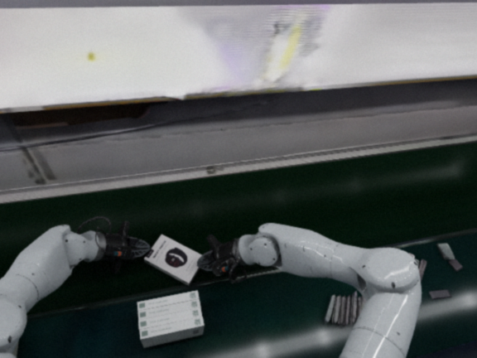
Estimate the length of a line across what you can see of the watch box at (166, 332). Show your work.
True size ≈ 16.2 cm
Endpoints: (140, 339), (204, 324)
Apparent size = √((204 − 140)² + (339 − 324)²) = 66 px
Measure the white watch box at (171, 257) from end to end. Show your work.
True size ≈ 16.4 cm
Endpoints: (152, 247), (197, 271)
Apparent size = √((197 − 152)² + (271 − 247)²) = 51 px
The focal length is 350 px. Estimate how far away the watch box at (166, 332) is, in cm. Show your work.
Depth = focal length × true size / apparent size = 350 × 16.2 / 66 = 85.9 cm
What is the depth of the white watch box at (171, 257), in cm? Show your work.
Depth = focal length × true size / apparent size = 350 × 16.4 / 51 = 112.5 cm
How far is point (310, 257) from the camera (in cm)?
78.3
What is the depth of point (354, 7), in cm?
124.9
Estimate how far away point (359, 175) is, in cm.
140.0
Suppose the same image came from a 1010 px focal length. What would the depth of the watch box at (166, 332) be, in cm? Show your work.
Depth = focal length × true size / apparent size = 1010 × 16.2 / 66 = 247.9 cm
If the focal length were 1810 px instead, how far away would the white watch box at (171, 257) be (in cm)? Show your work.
Depth = focal length × true size / apparent size = 1810 × 16.4 / 51 = 582.0 cm
